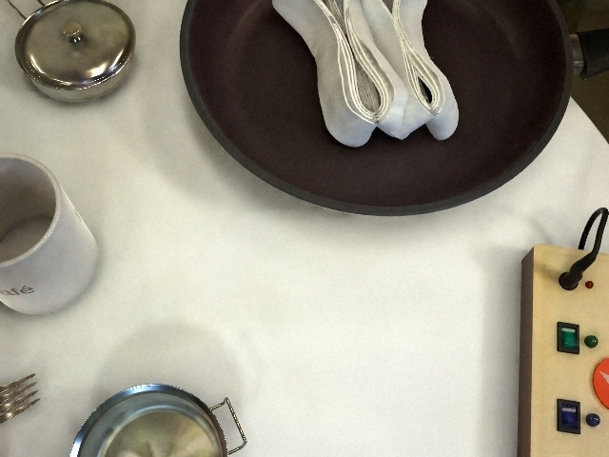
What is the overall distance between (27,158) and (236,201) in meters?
0.163

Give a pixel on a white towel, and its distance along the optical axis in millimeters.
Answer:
[384,51], 561 millimeters

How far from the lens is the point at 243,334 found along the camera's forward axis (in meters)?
0.500

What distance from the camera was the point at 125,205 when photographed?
54.1 cm

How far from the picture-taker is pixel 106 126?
0.570 metres

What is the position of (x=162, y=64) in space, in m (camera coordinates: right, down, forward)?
(-0.125, -0.144, 0.597)

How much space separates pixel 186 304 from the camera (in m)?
0.509

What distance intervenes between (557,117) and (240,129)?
249 millimetres

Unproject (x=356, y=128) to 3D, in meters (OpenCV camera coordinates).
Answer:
(0.041, -0.078, 0.531)

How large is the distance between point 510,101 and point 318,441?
32.6cm

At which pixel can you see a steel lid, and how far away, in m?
(106, 32), 0.565 m

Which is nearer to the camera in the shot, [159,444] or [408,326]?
[159,444]

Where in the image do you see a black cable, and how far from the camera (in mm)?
(576,277), 476 mm

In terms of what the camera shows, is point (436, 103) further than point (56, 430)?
Yes

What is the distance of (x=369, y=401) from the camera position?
483mm

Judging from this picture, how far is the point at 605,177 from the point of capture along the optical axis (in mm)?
562

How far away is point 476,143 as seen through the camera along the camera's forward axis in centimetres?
56.6

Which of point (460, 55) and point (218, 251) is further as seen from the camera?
point (460, 55)

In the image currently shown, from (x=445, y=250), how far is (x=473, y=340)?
7.3 centimetres

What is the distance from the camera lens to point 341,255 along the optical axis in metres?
0.528
